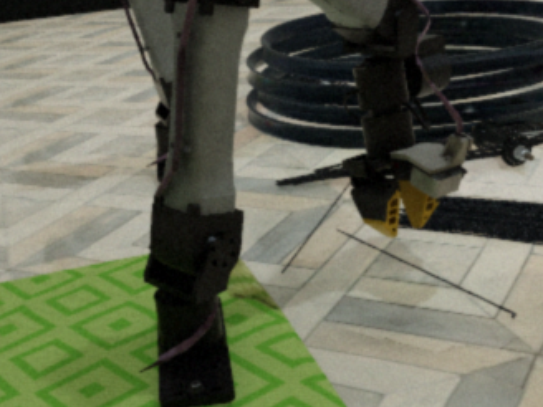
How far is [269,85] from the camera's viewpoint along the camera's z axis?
1661 mm

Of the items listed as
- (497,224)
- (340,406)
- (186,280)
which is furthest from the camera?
(497,224)

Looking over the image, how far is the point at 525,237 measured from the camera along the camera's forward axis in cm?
112.2

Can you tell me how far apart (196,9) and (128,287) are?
400 mm

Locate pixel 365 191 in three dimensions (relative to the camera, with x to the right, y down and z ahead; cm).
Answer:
(10.7, -1.5, 103.9)

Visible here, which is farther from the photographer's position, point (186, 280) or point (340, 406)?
point (186, 280)

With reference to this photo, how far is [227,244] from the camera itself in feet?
2.806

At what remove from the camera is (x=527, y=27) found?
1893 mm

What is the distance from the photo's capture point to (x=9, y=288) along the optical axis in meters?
1.107

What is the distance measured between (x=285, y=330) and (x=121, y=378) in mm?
180

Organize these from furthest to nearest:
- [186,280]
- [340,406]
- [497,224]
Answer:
[497,224] > [186,280] > [340,406]

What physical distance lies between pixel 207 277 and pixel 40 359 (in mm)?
221

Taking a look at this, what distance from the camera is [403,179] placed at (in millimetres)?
1081

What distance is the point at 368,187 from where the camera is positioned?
1.038 metres

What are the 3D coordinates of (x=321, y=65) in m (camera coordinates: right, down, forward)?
(0.089, -0.245, 1.595)

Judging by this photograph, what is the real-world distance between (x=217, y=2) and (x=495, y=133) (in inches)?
29.03

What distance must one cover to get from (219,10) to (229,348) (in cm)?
34.1

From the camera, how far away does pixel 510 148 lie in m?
1.349

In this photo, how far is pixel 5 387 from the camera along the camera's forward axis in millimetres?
890

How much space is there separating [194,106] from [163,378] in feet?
0.842

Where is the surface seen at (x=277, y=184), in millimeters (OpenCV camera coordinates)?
(8, -29, 1369)

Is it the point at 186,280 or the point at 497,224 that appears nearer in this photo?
the point at 186,280
